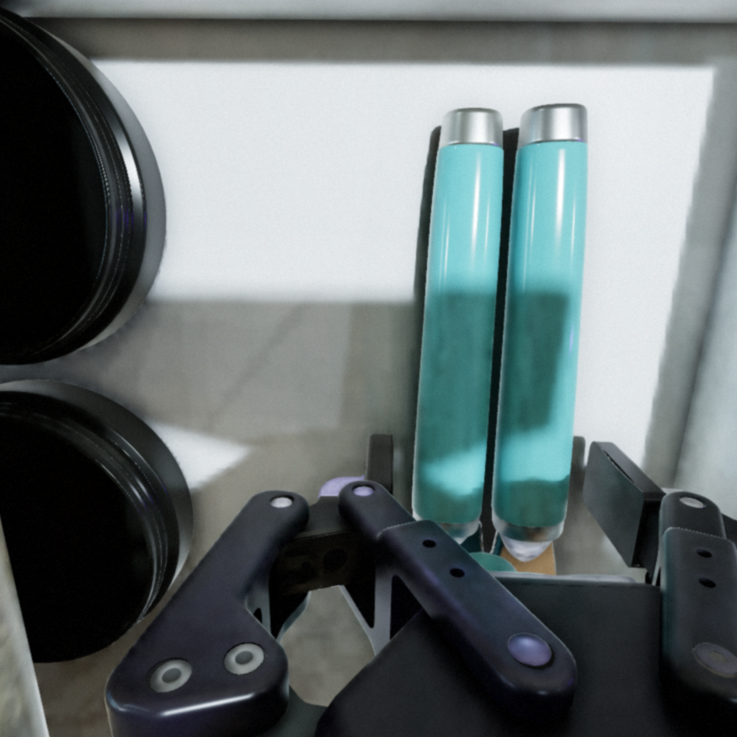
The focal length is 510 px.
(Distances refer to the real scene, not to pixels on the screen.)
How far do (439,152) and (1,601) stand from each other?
138 mm

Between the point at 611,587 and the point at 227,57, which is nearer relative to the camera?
the point at 611,587

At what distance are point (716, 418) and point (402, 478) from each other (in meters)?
0.101

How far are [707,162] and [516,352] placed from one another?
0.261 ft

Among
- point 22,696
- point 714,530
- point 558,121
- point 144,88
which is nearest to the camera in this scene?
point 22,696

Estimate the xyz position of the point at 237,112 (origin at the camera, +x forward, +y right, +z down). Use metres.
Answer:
(0.153, -0.038, -0.074)

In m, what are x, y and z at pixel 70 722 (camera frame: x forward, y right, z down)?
(0.214, -0.128, 0.153)

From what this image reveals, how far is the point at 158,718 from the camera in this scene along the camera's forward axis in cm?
6.3

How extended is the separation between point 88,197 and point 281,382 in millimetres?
80

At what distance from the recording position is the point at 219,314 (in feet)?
0.551

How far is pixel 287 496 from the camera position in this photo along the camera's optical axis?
11.6cm

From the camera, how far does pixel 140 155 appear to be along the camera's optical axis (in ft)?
0.475

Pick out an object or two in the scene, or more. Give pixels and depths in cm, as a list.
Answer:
- can opener (539,451): 14.8 cm

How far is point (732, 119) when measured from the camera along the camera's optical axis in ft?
0.485

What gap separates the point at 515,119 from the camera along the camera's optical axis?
150 mm

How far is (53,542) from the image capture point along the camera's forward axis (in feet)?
0.616

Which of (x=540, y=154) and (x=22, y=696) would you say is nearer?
(x=22, y=696)

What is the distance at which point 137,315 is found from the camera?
0.555 ft
